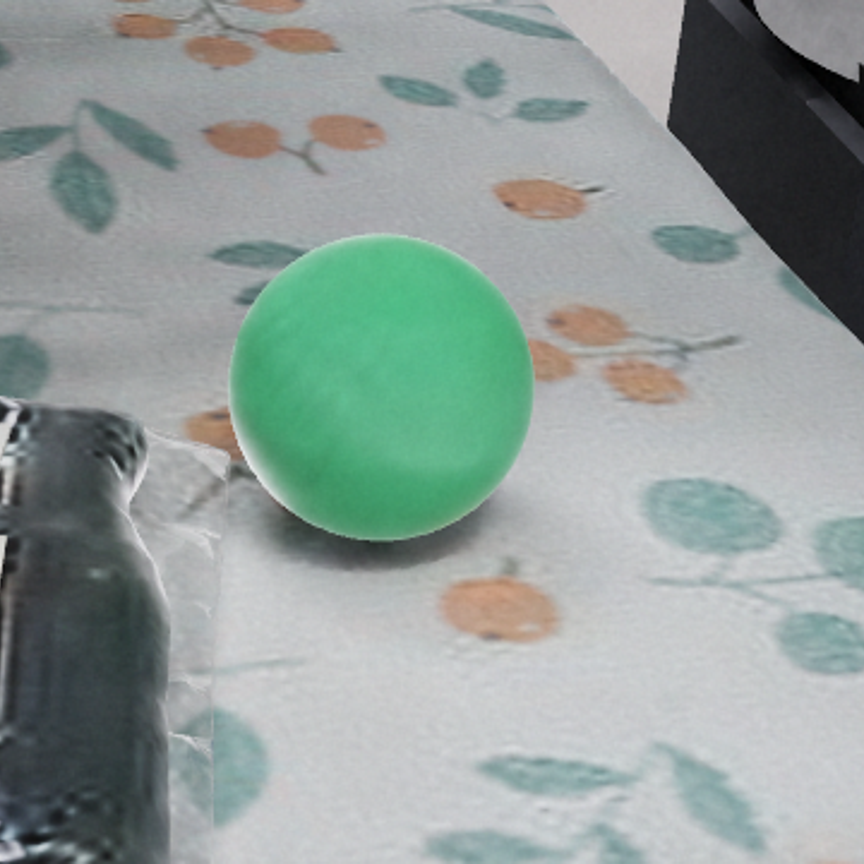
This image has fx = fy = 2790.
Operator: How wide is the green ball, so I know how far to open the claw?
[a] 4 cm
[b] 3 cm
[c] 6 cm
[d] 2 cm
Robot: c
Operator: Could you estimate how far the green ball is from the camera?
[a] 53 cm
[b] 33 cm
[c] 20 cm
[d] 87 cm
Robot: a
